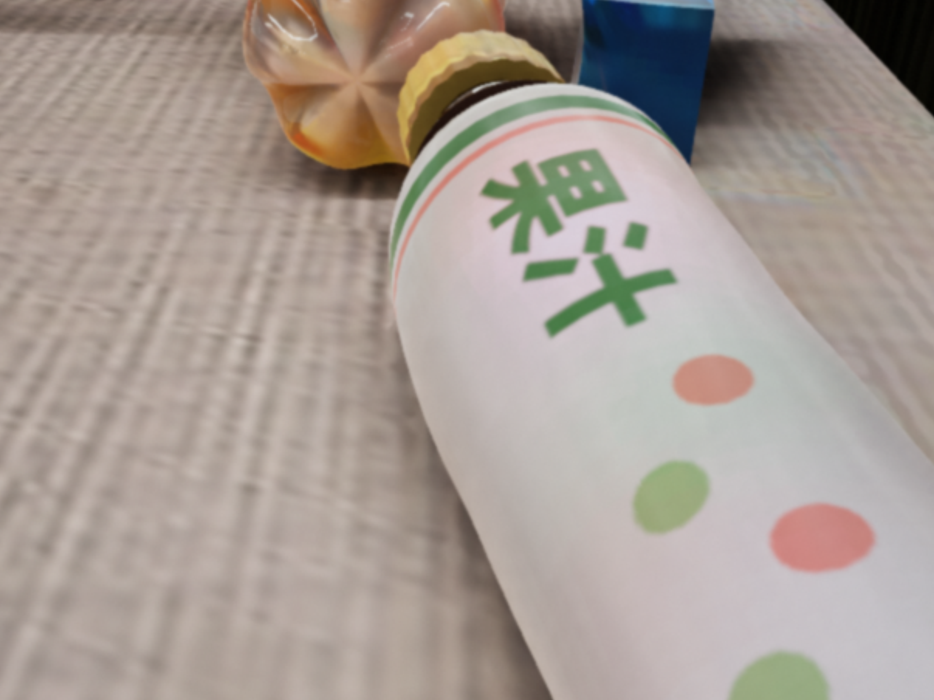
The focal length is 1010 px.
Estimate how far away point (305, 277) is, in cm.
23.2
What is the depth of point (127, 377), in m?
0.198
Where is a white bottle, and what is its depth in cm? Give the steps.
Position in the image: (561, 372)
Edge pixels: (537, 665), (864, 383)
Size in the image = √((864 - 537)² + (665 - 383)²) = 432 px
True size ≈ 5.3 cm
Distance = focal length × true size / size in the image = 1010 × 5.3 / 432 = 12.4 cm
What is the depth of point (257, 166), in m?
0.277
